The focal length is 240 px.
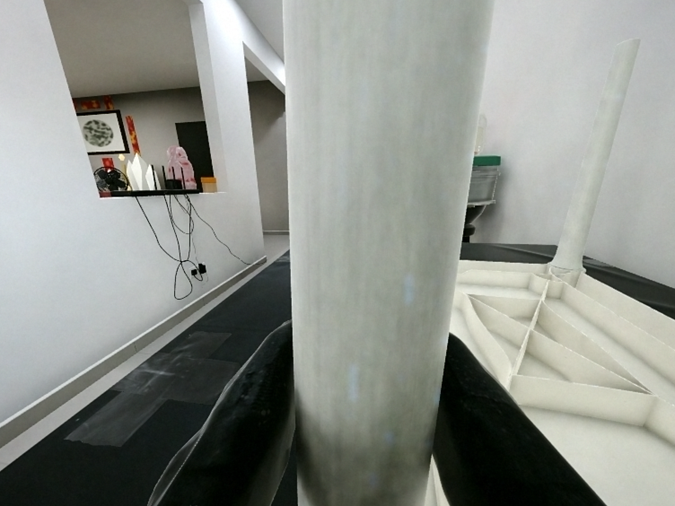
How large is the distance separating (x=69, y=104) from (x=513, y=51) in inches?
83.76

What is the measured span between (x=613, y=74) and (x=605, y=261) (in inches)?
19.21

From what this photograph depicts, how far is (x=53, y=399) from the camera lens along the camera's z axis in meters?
1.09

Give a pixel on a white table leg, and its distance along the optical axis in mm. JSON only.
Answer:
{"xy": [597, 139], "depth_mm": 428}

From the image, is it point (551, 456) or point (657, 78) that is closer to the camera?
point (551, 456)

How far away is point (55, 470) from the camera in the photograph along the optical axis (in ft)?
0.63

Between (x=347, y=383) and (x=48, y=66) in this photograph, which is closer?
(x=347, y=383)

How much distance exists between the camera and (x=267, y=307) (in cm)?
44.0

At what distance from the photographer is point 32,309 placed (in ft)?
3.36

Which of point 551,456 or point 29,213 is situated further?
point 29,213

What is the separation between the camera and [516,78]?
110.7 cm

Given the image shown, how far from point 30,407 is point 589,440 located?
1.81 m

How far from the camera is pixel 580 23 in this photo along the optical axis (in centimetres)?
76.0

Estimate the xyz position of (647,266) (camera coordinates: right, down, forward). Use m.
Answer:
(0.714, 0.030, 0.549)

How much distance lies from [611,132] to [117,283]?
2017 millimetres

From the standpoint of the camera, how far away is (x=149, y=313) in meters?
1.56

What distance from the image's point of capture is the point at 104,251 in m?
1.29

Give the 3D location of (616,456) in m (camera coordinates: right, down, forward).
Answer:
(0.226, 0.165, 0.193)
